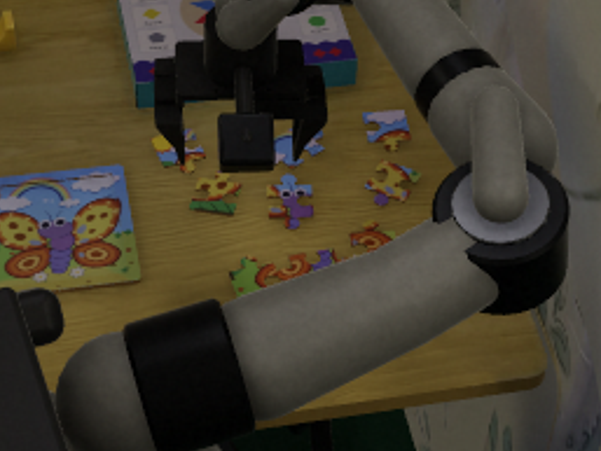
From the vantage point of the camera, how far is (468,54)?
1164mm

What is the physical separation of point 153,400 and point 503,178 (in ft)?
0.837

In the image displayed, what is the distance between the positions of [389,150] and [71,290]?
34.6cm

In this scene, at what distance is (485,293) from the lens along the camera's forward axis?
107.7 cm

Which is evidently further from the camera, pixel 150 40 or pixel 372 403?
pixel 150 40

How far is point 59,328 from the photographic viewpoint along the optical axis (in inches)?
40.08

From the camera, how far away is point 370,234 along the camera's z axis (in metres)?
1.587

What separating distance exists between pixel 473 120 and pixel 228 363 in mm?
234

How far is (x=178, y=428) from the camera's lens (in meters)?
1.033

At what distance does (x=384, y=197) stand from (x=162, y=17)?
12.35 inches

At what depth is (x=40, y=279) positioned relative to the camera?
1.538 metres

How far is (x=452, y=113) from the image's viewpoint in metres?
1.143

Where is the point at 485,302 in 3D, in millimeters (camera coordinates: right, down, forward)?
(117, 49, 1085)

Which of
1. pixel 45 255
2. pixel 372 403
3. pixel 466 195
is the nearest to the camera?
pixel 466 195

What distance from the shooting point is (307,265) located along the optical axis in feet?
5.114

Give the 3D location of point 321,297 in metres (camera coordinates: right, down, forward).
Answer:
(0.013, 0.044, 1.051)

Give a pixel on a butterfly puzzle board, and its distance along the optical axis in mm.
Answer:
(80, 248), 1565 mm

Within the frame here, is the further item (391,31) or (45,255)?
(45,255)
